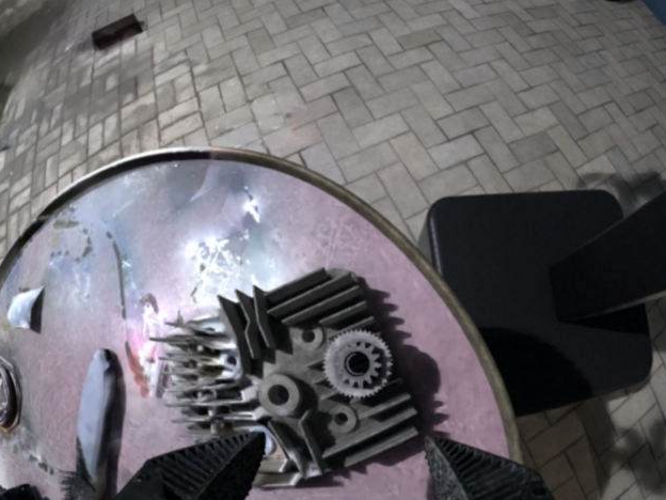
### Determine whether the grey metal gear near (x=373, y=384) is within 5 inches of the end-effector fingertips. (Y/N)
Y

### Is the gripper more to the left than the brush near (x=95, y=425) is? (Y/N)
N

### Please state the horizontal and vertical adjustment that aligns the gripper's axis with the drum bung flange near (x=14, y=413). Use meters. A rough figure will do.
left: 0.35 meters, then down: 0.09 meters

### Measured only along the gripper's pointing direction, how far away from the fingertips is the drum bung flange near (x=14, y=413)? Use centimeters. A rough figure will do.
approx. 6 centimeters

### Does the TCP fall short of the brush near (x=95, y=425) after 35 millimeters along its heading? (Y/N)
Y

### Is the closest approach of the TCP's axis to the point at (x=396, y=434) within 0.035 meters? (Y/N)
N

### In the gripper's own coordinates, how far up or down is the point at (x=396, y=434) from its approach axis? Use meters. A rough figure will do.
down: 0.05 meters

